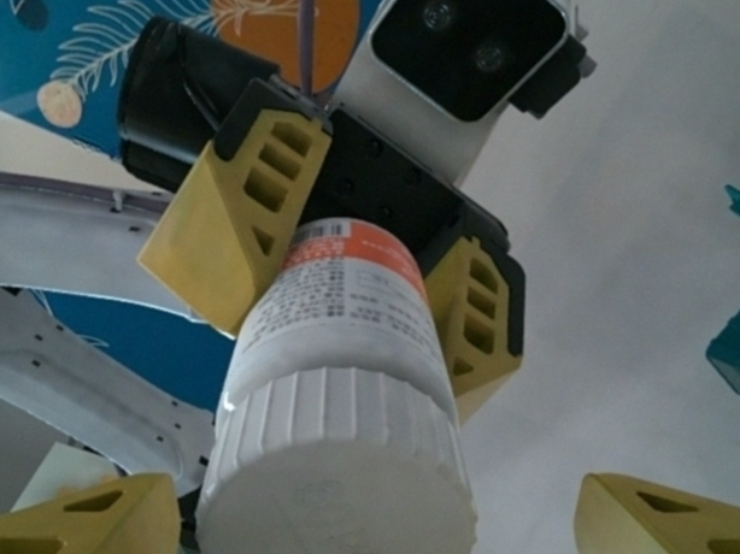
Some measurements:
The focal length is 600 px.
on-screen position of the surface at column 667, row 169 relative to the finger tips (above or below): above
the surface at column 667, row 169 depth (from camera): 12.8 in
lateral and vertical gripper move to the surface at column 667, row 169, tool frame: right 6.5 in, down 0.6 in
